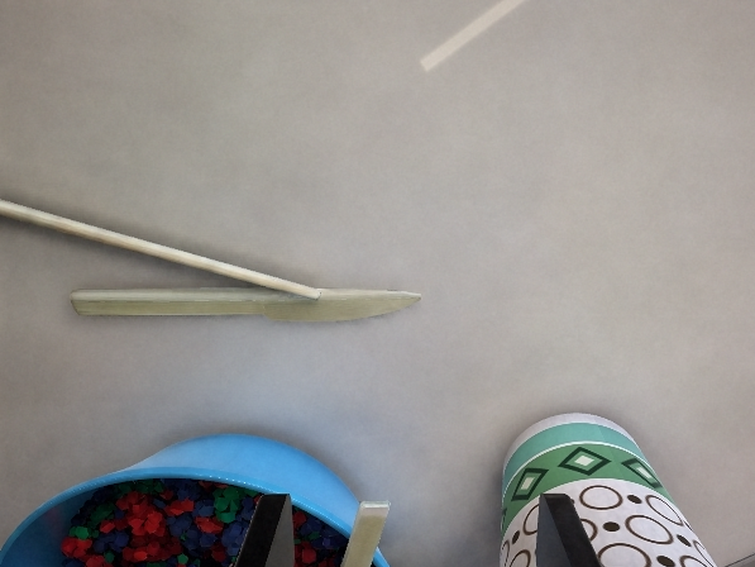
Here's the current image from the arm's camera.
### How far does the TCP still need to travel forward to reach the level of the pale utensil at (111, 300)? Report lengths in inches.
approx. 4.8 inches

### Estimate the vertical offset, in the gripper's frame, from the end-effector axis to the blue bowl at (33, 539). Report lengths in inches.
down 2.6 inches

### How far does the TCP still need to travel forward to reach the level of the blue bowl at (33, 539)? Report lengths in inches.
approx. 3.3 inches

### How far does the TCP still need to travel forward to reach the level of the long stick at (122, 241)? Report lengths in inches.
approx. 4.5 inches

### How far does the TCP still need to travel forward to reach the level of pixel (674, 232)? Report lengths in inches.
approx. 4.3 inches

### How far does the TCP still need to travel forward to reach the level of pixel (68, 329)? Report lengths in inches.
approx. 5.1 inches

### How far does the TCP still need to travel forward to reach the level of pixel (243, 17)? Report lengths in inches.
approx. 4.2 inches

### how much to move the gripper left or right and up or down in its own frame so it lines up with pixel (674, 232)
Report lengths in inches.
right 4.0 inches and up 2.1 inches

